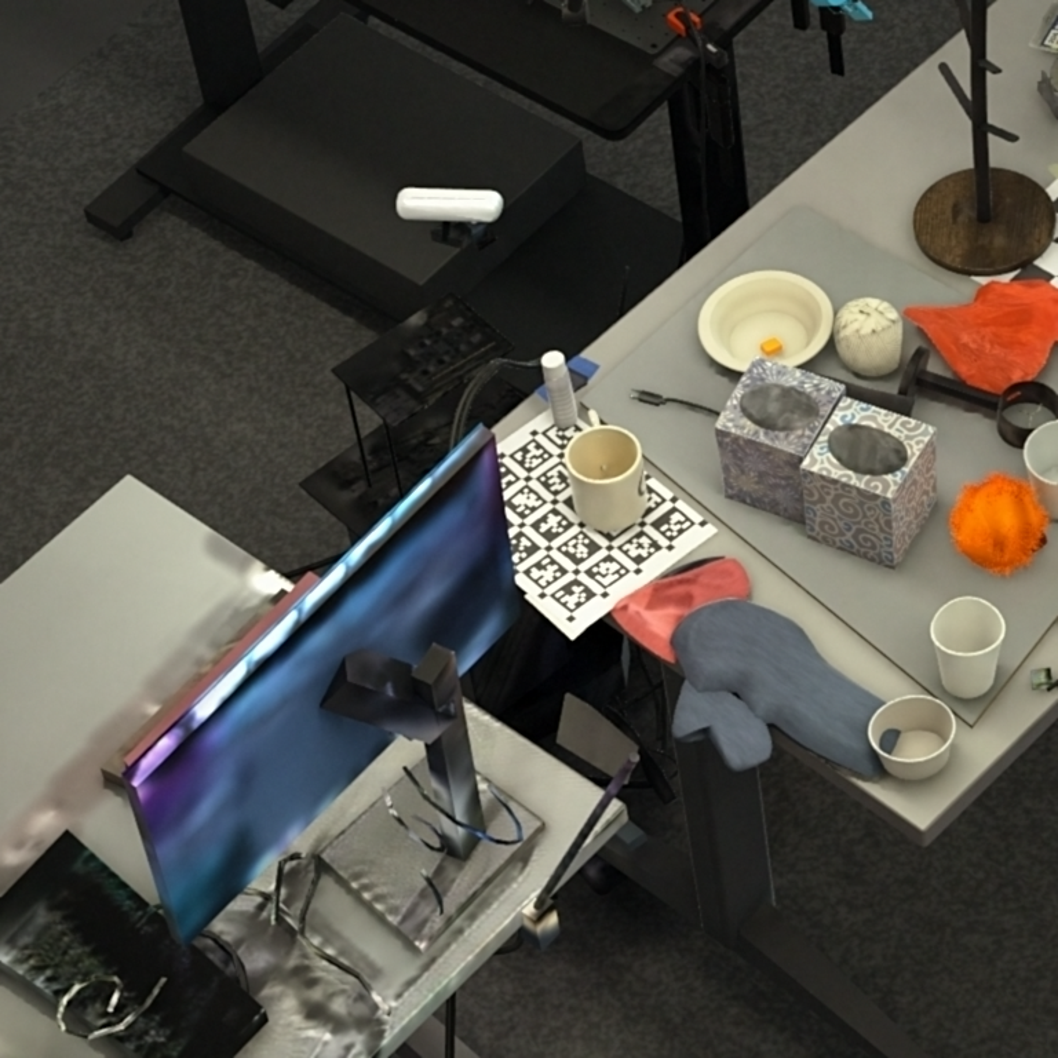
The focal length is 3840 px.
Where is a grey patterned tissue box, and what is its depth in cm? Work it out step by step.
Position in the image: (880, 511)
Edges: (844, 552), (895, 413)
Apparent size = √((895 - 844)² + (552 - 413)²) = 148 px
Physical size ≈ 16.9 cm
Depth = focal length × physical size / apparent size = 3840 × 16.9 / 148 = 438.5 cm
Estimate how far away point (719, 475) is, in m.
4.384
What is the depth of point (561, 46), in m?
4.800
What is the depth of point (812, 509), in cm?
426.0
